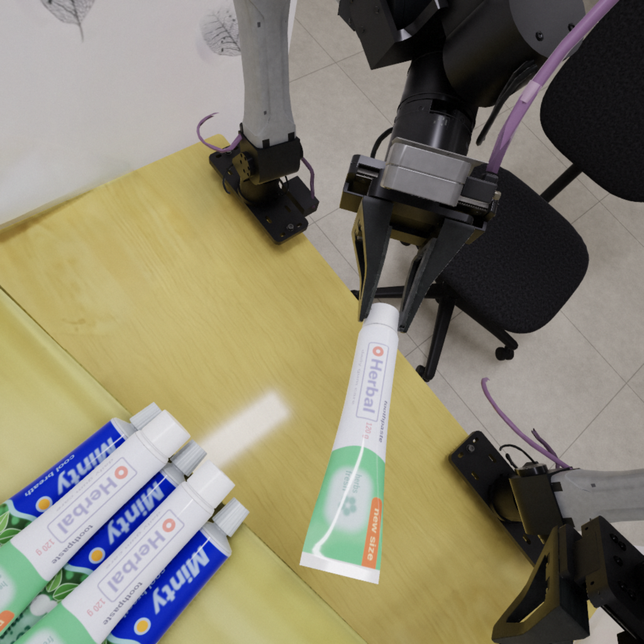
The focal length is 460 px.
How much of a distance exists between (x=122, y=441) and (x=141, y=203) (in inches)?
23.04

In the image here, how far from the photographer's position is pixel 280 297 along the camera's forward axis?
772 millimetres

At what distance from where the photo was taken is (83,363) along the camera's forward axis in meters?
0.672

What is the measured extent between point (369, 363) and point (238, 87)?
722 mm

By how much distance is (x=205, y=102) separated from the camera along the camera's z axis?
31.87 inches

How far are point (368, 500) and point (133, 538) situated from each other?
13.9cm

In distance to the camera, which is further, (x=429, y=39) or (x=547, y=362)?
(x=547, y=362)

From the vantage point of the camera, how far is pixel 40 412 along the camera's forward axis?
1.058 ft

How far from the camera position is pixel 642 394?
5.810ft

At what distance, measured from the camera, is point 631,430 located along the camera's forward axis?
170.4 cm

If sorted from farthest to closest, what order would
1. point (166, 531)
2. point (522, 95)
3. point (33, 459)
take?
point (33, 459) > point (166, 531) > point (522, 95)

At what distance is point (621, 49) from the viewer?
103.6 cm

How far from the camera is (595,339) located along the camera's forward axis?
1.817 metres

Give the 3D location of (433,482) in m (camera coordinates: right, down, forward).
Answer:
(0.172, 0.248, 0.715)

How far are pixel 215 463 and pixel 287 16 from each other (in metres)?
0.578

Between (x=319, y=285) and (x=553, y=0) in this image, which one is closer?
(x=553, y=0)

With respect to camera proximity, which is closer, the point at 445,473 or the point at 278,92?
the point at 278,92

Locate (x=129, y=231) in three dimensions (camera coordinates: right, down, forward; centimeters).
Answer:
(-31.5, -14.8, 75.9)

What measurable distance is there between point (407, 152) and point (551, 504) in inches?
18.86

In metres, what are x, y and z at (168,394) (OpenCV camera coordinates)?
(-0.225, 0.106, 0.681)

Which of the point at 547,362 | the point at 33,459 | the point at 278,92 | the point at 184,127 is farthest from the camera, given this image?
the point at 547,362

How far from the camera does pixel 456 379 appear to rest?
1.631 meters

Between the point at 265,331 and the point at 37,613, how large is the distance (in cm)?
50.9
